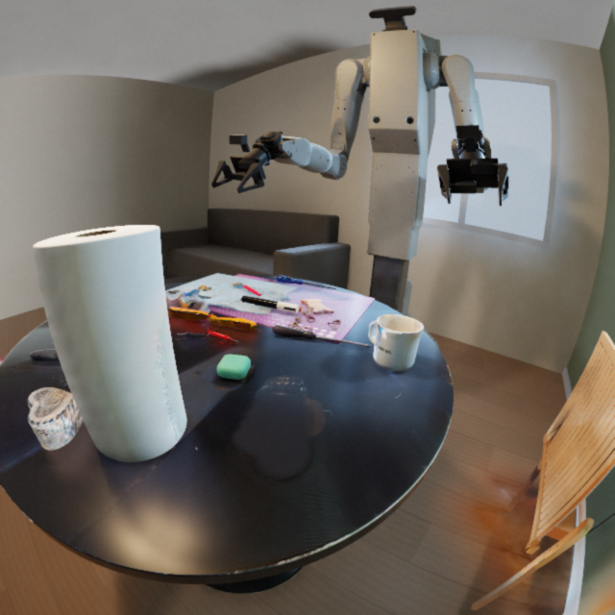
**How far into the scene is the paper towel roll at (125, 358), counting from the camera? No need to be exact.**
22 cm

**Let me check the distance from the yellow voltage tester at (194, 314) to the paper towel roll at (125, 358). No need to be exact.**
38 cm

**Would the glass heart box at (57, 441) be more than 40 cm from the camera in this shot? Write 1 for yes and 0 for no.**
0

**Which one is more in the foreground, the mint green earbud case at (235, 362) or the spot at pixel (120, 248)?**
The spot at pixel (120, 248)

